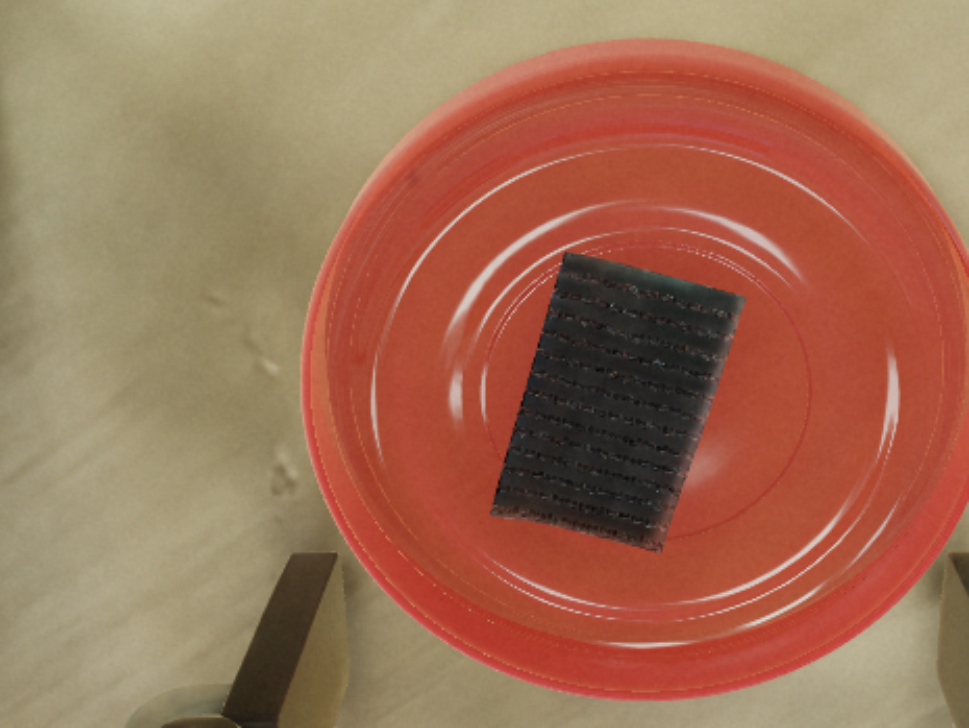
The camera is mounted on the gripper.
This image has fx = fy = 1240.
| the red round lid span across | 9 cm |
| sensor-to-red round lid distance | 16 cm |
